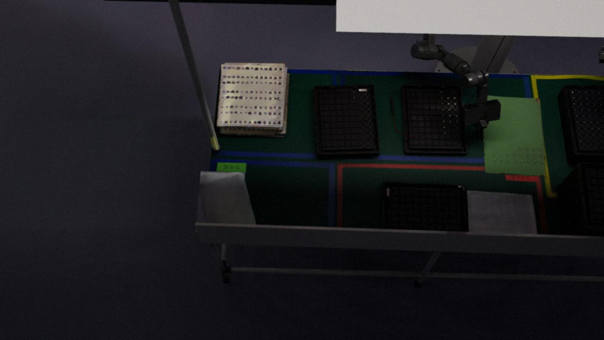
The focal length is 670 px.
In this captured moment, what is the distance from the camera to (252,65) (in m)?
3.201

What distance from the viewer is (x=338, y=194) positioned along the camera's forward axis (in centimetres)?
302.3

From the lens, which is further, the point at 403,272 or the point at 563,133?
the point at 403,272

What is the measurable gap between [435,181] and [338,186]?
1.471 ft

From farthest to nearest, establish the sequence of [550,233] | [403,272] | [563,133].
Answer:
[403,272] → [563,133] → [550,233]

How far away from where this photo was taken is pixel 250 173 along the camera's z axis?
10.059ft

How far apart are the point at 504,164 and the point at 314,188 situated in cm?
88.9

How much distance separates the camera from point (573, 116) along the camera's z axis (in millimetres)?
3080

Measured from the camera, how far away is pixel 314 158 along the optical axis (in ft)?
10.162

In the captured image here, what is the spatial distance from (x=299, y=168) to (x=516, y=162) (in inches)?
39.62

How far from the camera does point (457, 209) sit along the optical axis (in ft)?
9.752

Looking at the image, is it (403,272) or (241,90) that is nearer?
(241,90)

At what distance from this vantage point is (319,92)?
10.496 feet

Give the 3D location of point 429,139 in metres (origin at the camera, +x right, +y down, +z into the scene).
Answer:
(0.596, -0.143, 3.122)

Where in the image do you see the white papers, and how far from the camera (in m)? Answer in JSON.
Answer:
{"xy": [211, 177], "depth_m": 3.046}

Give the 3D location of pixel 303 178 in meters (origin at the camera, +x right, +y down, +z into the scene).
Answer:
(0.005, 0.040, 3.055)

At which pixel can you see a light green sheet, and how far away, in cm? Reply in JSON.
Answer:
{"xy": [510, 130], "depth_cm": 315.4}

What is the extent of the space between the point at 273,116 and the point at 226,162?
0.308 meters

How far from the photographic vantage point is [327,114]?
3148mm
